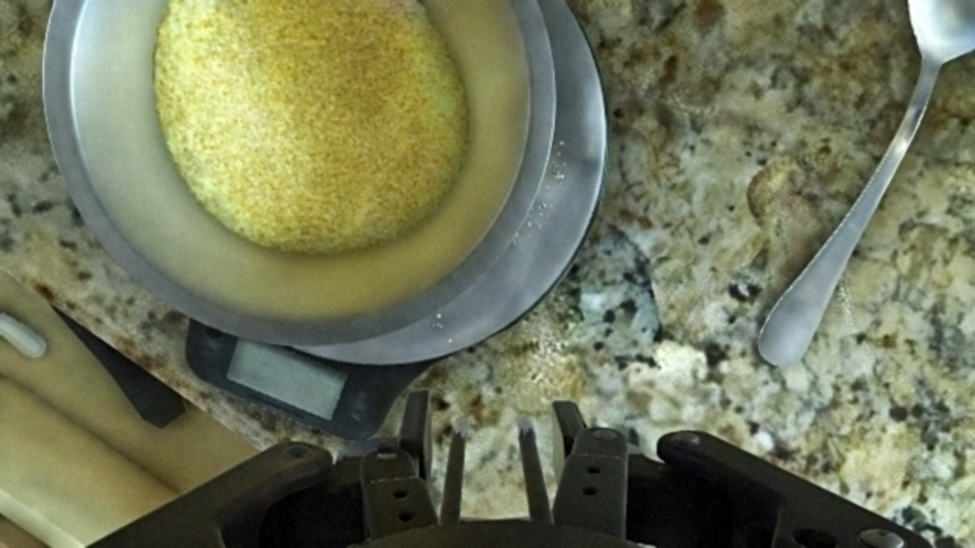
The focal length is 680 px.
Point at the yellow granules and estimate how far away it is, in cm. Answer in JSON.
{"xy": [264, 133], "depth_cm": 21.0}
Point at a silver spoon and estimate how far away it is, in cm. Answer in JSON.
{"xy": [802, 312], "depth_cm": 27.5}
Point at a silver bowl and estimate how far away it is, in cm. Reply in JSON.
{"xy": [226, 280], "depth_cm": 19.7}
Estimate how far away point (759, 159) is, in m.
0.273
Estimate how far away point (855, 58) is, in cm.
26.9
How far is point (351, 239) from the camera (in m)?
0.222
